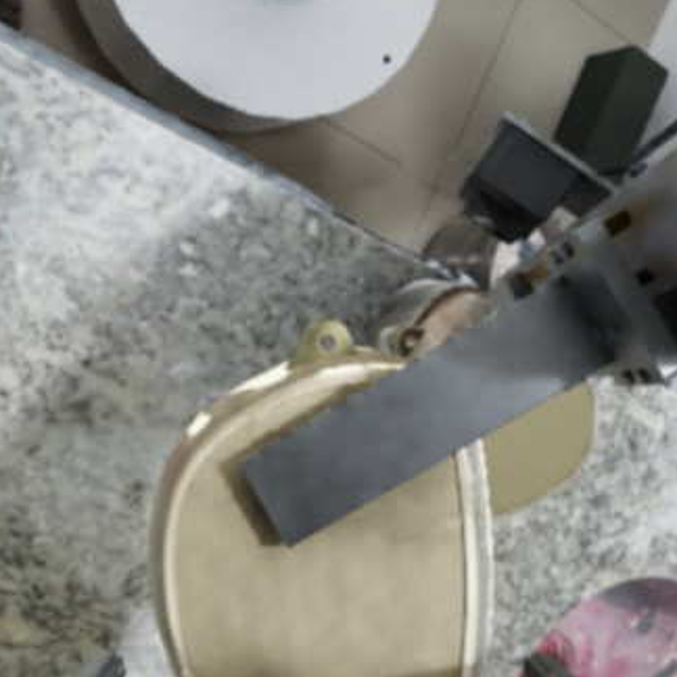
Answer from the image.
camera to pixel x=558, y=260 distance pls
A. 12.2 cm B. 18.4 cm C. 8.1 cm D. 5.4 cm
B.
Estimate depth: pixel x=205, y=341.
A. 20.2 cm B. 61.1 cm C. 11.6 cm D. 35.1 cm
D.
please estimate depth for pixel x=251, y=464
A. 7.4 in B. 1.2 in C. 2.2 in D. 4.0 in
A.
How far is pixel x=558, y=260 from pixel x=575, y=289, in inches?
0.3 in
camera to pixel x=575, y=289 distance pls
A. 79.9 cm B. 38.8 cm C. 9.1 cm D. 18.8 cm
D.
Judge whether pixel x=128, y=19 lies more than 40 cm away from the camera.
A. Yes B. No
A.
